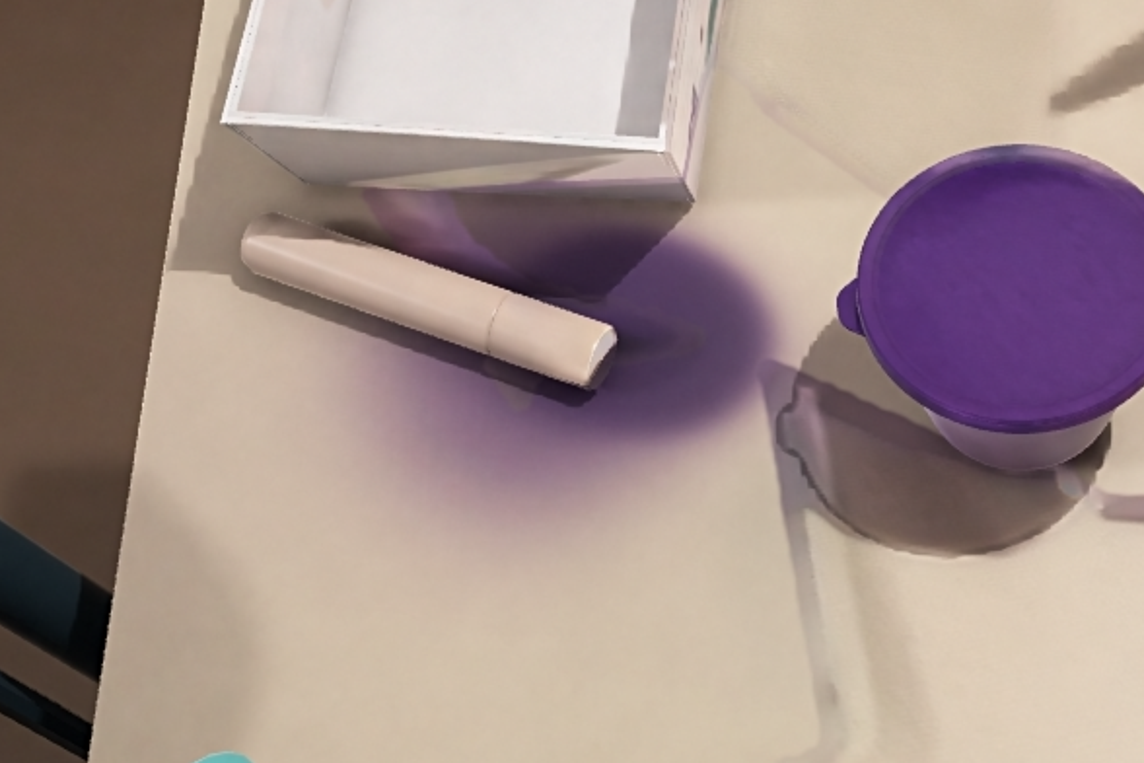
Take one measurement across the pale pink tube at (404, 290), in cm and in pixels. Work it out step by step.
True size ≈ 15.9 cm
Edges: (243, 235), (612, 362)
Apparent size = √((612 - 243)² + (362 - 235)²) = 390 px
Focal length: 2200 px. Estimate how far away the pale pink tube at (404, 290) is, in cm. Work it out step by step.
Distance from the camera = focal length · true size / apparent size = 2200 · 15.9 / 390 = 89.7 cm
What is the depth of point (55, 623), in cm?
94.5
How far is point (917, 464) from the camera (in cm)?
81.3
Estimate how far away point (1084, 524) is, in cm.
79.2
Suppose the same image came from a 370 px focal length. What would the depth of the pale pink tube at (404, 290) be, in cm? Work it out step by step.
Distance from the camera = focal length · true size / apparent size = 370 · 15.9 / 390 = 15.1 cm
